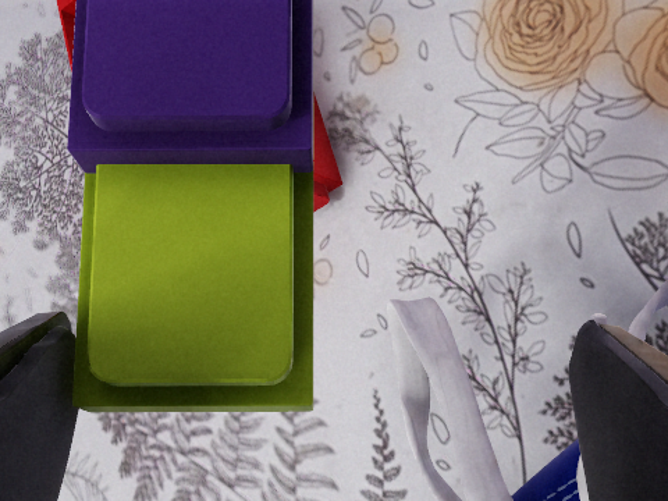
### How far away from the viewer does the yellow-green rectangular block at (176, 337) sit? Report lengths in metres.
0.135 m or so.

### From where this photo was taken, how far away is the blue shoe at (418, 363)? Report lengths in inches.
9.6 in from the camera.

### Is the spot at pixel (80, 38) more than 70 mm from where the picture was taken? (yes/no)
yes

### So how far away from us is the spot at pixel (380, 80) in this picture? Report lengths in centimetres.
Roughly 29.9 cm.

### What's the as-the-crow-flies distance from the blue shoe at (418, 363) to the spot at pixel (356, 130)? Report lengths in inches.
My estimate is 3.3 in.

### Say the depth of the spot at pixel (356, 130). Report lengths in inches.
I'd say 11.8 in.

